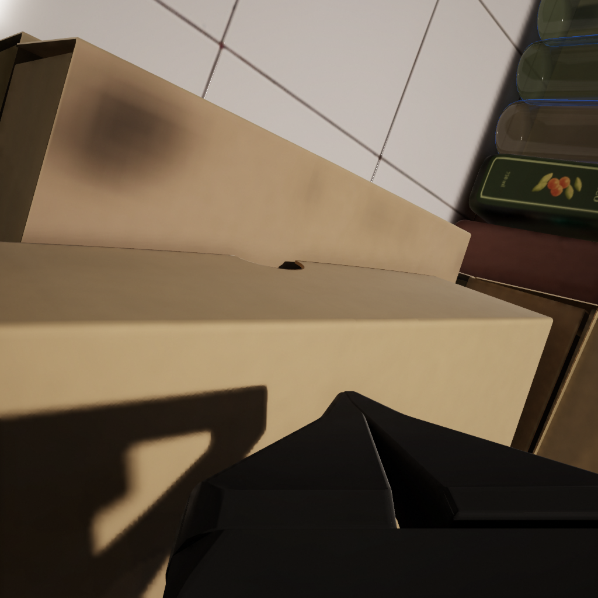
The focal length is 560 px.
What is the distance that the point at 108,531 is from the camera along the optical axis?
12.6 cm

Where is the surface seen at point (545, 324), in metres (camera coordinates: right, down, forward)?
(0.104, 0.011, 0.236)

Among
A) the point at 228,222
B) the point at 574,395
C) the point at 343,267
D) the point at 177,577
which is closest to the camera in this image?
the point at 177,577

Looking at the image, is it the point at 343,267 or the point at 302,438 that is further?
the point at 343,267

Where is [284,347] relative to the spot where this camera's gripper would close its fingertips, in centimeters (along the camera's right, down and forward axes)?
(-1.5, -1.5, 1.3)

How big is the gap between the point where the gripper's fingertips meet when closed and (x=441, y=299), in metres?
0.105

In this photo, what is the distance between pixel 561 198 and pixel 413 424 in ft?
1.866

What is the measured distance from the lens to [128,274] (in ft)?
0.484

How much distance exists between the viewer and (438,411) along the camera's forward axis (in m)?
0.202

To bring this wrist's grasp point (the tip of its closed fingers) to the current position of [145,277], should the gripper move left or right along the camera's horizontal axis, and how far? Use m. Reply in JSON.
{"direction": "left", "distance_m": 0.052}

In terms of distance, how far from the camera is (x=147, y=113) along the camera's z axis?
0.177 m

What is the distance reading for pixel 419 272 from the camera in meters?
0.286

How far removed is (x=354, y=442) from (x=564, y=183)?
0.590m

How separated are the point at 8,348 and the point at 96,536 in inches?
2.01

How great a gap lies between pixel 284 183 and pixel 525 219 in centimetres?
47.2

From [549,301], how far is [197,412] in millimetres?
217

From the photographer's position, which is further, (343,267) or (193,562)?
(343,267)

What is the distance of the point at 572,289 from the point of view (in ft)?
1.775

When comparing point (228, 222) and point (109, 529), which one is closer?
point (109, 529)

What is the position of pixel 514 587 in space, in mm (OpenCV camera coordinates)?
(17, 22, 43)

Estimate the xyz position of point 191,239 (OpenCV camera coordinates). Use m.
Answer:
(-0.038, -0.021, 0.197)

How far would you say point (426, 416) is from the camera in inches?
7.79

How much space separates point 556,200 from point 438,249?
0.357 m

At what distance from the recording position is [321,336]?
149mm

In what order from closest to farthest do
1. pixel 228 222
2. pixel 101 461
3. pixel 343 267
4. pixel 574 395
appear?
1. pixel 101 461
2. pixel 228 222
3. pixel 343 267
4. pixel 574 395

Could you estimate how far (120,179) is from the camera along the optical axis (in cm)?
17.6

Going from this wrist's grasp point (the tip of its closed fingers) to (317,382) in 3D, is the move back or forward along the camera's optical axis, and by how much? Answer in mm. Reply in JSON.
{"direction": "forward", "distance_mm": 26}
